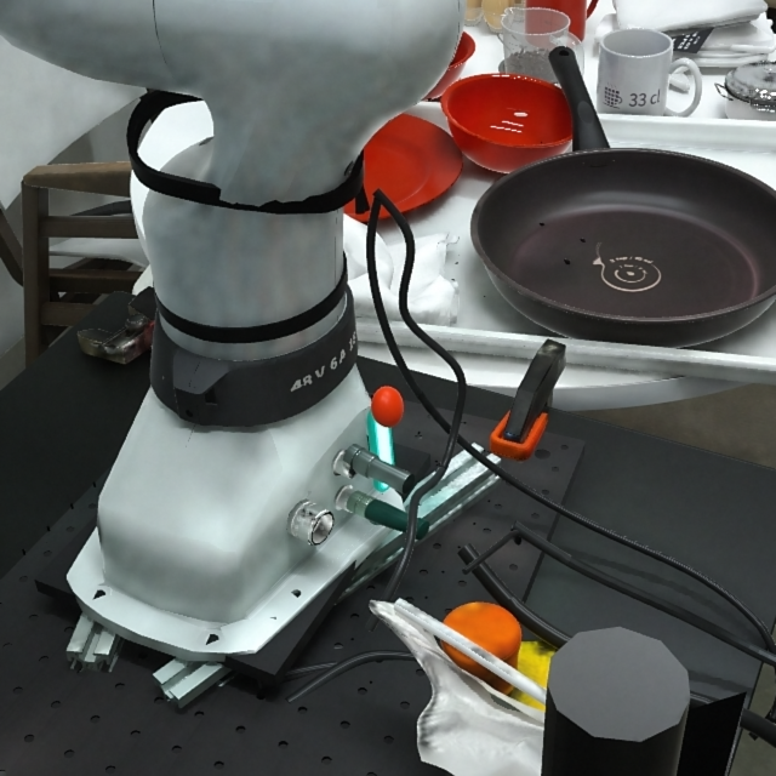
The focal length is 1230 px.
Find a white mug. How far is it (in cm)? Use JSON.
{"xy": [639, 72], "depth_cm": 137.5}
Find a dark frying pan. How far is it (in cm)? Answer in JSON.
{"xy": [609, 262], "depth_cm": 121.1}
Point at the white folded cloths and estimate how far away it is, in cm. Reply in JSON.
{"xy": [686, 43], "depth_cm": 152.1}
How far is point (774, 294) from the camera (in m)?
1.069
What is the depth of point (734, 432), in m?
2.100
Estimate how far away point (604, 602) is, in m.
0.777
